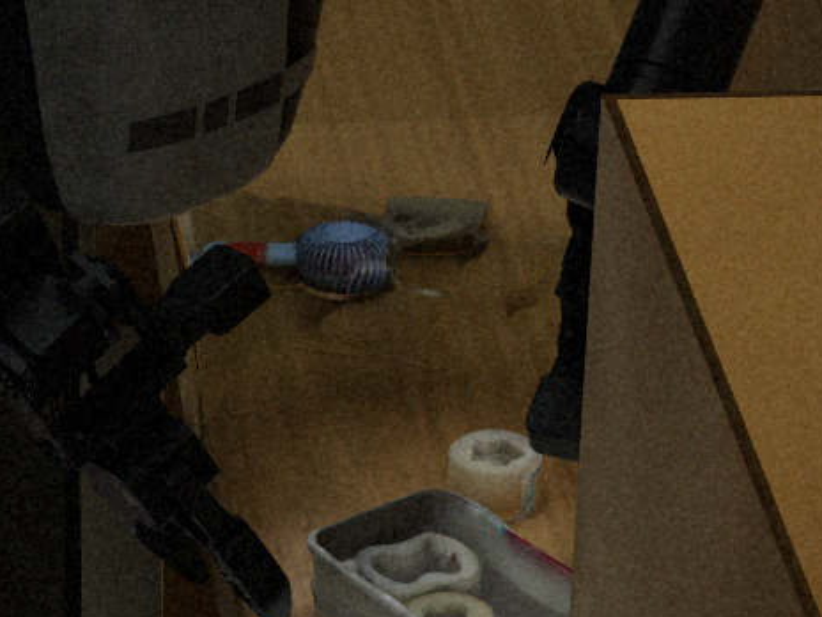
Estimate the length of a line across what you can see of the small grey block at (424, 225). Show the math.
Actual span ≈ 8.3 cm
Endpoints: (382, 225), (484, 225)
Apparent span = 484 − 382 = 102 px
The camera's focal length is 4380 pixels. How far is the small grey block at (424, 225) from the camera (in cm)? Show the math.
Depth = focal length × actual span / apparent span = 4380 × 8.3 / 102 = 356.4 cm
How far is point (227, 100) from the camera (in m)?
2.975
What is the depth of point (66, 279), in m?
2.676
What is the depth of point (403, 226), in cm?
354.0
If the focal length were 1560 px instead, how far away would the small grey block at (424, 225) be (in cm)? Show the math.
Depth = focal length × actual span / apparent span = 1560 × 8.3 / 102 = 126.9 cm
